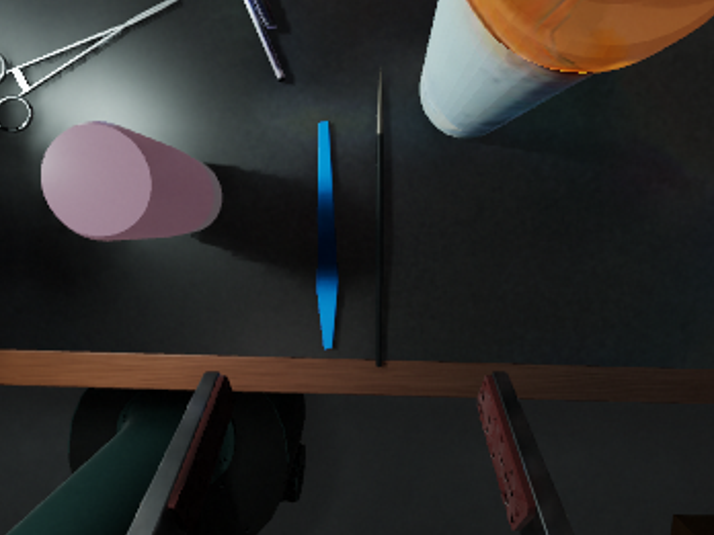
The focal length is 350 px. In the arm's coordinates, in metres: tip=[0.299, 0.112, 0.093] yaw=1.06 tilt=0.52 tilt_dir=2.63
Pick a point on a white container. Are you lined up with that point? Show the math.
White container: pixel (487, 58)
Where the gripper would land: (361, 316)
Gap right in the image ≈ 0.041 m
Gap up in the image ≈ 0.109 m
Image right, in the arm's axes = (cos(yaw), sin(yaw)) = (cos(1.06), sin(1.06)) = (0.489, 0.872)
Image up, in the arm's axes = (-sin(yaw), cos(yaw)) = (-0.872, 0.489)
Move = gap right · image right + gap up · image up = 0.041 · (0.489, 0.872) + 0.109 · (-0.872, 0.489) = (-0.075, 0.089) m
Target = tip + move = (0.299, 0.112) + (-0.075, 0.089) = (0.224, 0.201) m
Distance to move = √((-0.075)² + 0.089²) = 0.116 m
Lined up (within 0.02 m)? 0.116 ≥ 0.02, so no
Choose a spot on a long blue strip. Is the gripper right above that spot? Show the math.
Long blue strip: pixel (331, 277)
Where the gripper would land: (361, 316)
Gap right in the image ≈ -0.019 m
Gap up in the image ≈ 0.025 m
Image right, in the arm's axes = (cos(yaw), sin(yaw)) = (cos(1.06), sin(1.06)) = (0.489, 0.872)
Image up, in the arm's axes = (-sin(yaw), cos(yaw)) = (-0.872, 0.489)
Move = gap right · image right + gap up · image up = -0.019 · (0.489, 0.872) + 0.025 · (-0.872, 0.489) = (-0.031, -0.004) m
Target = tip + move = (0.299, 0.112) + (-0.031, -0.004) = (0.268, 0.108) m
Distance to move = √((-0.031)² + (-0.004)²) = 0.031 m
Lined up (within 0.02 m)? 0.031 ≥ 0.02, so no
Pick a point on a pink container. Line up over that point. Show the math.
Pink container: pixel (122, 162)
Where the gripper would land: (361, 316)
Gap right in the image ≈ -0.093 m
Gap up in the image ≈ 0.083 m
Image right, in the arm's axes = (cos(yaw), sin(yaw)) = (cos(1.06), sin(1.06)) = (0.489, 0.872)
Image up, in the arm's axes = (-sin(yaw), cos(yaw)) = (-0.872, 0.489)
Move = gap right · image right + gap up · image up = -0.093 · (0.489, 0.872) + 0.083 · (-0.872, 0.489) = (-0.118, -0.041) m
Target = tip + move = (0.299, 0.112) + (-0.118, -0.041) = (0.181, 0.071) m
Distance to move = √((-0.118)² + (-0.041)²) = 0.125 m
Lined up already (within 0.02 m)? 0.125 ≥ 0.02, so no
